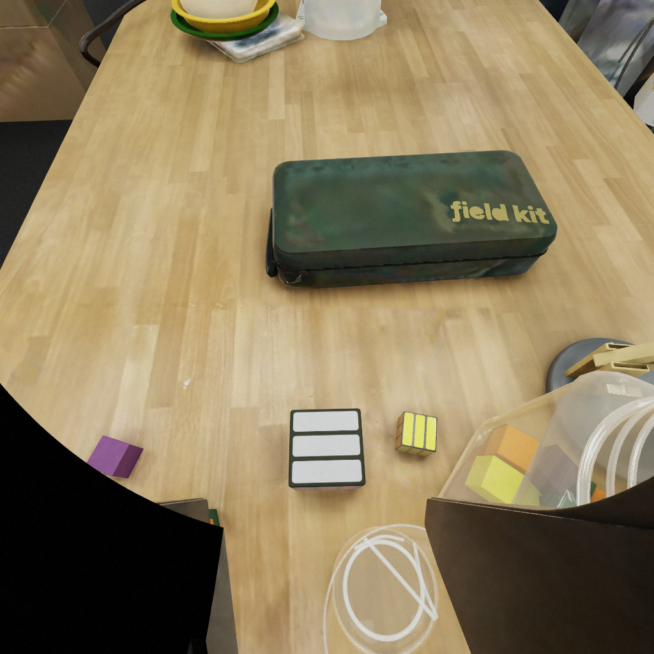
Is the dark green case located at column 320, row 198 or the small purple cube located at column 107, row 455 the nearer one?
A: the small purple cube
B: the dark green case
A
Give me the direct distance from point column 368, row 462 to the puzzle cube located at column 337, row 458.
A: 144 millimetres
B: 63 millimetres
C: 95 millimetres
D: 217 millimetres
B
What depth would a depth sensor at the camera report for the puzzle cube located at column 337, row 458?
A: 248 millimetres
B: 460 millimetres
A
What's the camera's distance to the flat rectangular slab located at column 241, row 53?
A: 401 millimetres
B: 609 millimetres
B
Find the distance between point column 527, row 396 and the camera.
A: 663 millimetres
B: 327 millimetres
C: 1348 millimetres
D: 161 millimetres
B
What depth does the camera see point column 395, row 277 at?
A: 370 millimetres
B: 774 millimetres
A
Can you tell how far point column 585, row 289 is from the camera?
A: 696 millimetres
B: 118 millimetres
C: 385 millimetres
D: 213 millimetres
C
